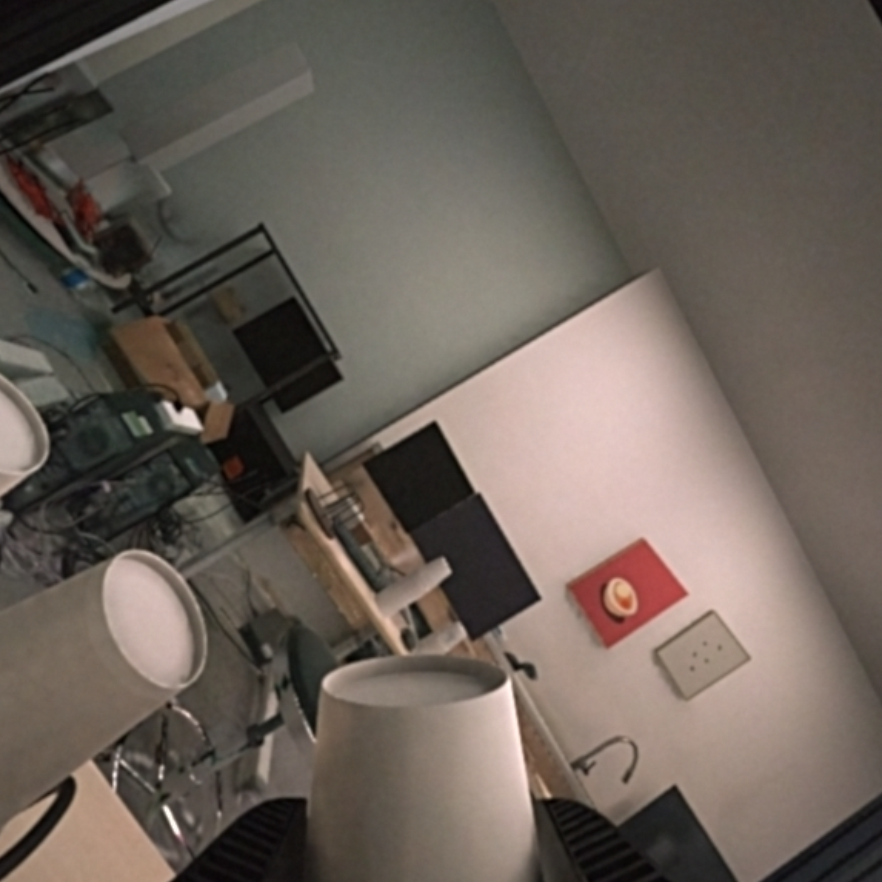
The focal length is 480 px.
Quick one: fingertip distance to the double cup holder at <68, 784>, in meters? A rough figure will do. Use a full sentence.
The straight-line distance between the gripper tips and the double cup holder at <68, 784> is 0.15 m.
